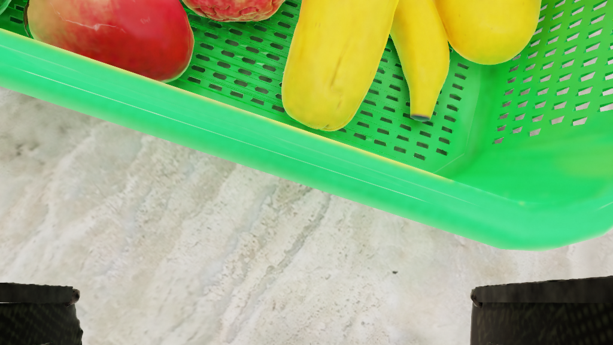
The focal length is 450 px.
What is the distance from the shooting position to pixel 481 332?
8.4 centimetres

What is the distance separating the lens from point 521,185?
0.19 meters

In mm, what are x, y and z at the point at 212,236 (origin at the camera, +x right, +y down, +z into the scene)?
(-49, 33, 231)

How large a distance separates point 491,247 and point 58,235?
9.03 inches

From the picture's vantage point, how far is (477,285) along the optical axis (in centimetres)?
24.7

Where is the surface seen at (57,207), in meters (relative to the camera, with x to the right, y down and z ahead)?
(-0.124, 0.017, 0.222)

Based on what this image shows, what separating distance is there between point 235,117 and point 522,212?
0.10 meters

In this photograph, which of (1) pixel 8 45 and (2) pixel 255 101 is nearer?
(1) pixel 8 45

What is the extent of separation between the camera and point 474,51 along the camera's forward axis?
22.7cm

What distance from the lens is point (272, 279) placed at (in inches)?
9.12

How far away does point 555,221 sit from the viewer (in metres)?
0.15

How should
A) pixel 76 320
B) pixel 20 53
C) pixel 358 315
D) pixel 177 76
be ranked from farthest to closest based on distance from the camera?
pixel 358 315 > pixel 177 76 > pixel 20 53 > pixel 76 320

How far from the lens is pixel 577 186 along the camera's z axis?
165mm

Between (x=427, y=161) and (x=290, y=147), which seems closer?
(x=290, y=147)

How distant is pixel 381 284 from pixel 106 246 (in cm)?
14.3

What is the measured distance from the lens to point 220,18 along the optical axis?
0.711 ft

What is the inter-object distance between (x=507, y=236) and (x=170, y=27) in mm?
161
